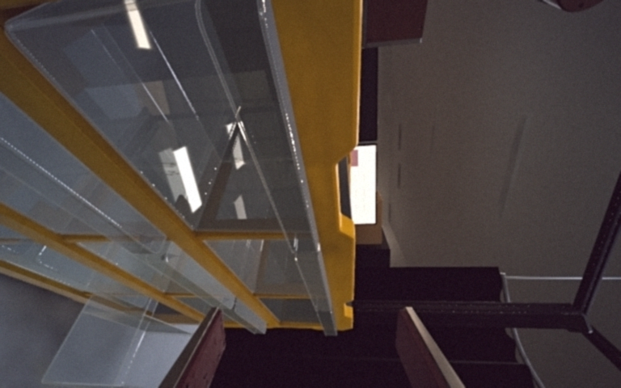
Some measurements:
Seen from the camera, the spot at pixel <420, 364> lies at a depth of 9.9 cm.
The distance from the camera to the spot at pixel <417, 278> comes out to 138.3 cm.
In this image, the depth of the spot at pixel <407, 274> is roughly 139.5 cm.
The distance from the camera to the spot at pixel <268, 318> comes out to 31.2 cm.
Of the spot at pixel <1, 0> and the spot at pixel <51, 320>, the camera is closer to the spot at pixel <1, 0>.
